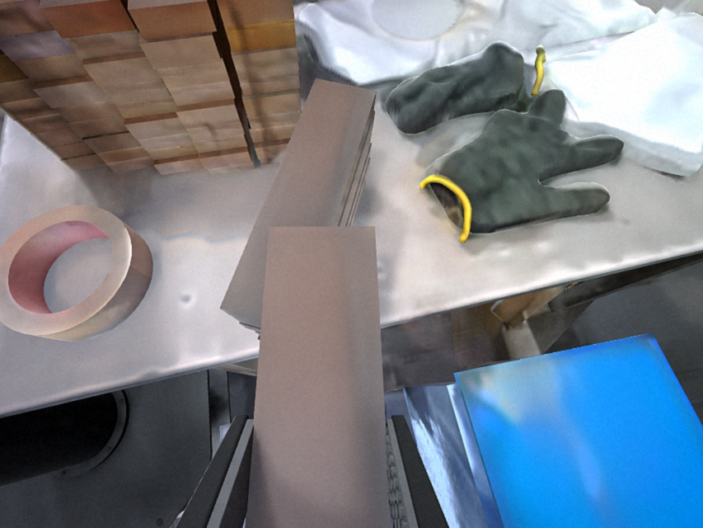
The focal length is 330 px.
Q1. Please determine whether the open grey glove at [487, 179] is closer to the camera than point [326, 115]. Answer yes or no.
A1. No

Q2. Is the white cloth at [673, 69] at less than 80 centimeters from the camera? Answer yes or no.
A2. Yes

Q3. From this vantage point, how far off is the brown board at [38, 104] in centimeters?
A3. It's about 24.8 centimeters away.

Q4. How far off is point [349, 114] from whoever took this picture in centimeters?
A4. It's roughly 22.2 centimeters from the lens.

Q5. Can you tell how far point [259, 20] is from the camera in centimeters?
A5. Estimated at 20.5 centimeters.

